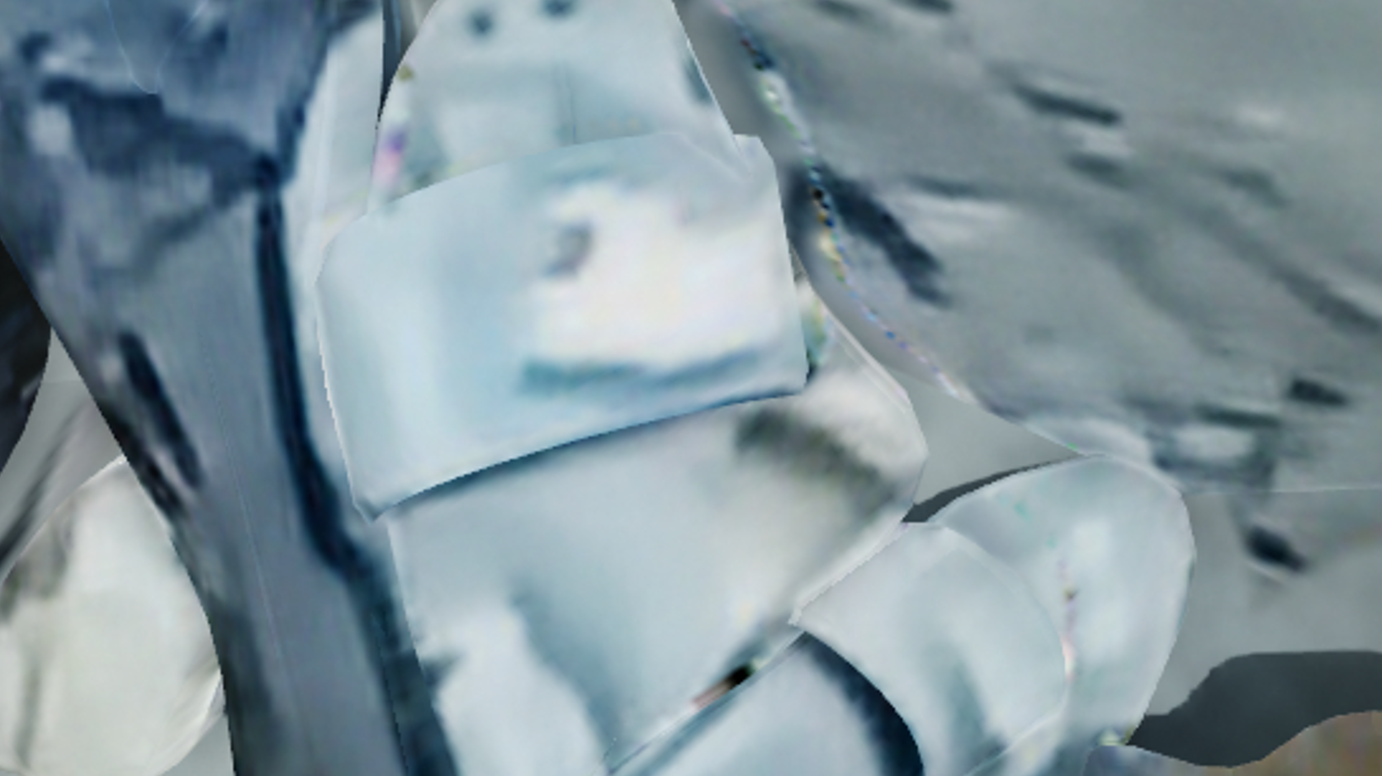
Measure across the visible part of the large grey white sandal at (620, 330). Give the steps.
Actual size ≈ 10.1 cm
Edges: (350, 486), (785, 235)
Apparent size = √((785 − 350)² + (486 − 235)²) = 502 px
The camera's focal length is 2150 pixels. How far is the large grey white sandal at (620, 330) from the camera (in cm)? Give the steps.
Distance from the camera = focal length × actual size ÷ apparent size = 2150 × 10.1 ÷ 502 = 43.3 cm
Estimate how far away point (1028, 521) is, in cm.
48.2
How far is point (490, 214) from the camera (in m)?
0.395
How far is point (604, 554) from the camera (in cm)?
45.2
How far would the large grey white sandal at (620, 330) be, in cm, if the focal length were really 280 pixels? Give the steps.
Distance from the camera = focal length × actual size ÷ apparent size = 280 × 10.1 ÷ 502 = 5.6 cm
